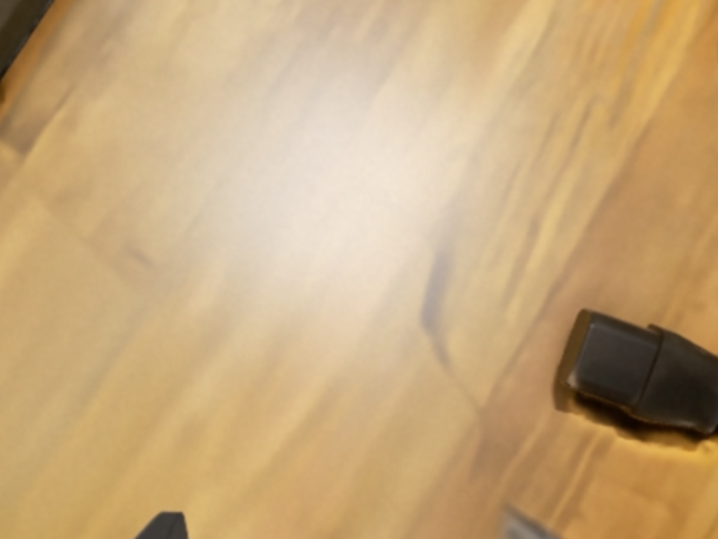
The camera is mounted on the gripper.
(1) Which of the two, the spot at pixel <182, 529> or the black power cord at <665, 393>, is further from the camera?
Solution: the black power cord at <665, 393>
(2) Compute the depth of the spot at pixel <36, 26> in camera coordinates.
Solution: 0.310 m
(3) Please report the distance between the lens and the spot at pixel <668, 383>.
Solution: 0.278 m
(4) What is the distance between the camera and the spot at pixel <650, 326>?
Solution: 0.291 m
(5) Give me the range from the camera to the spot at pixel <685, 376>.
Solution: 0.278 m
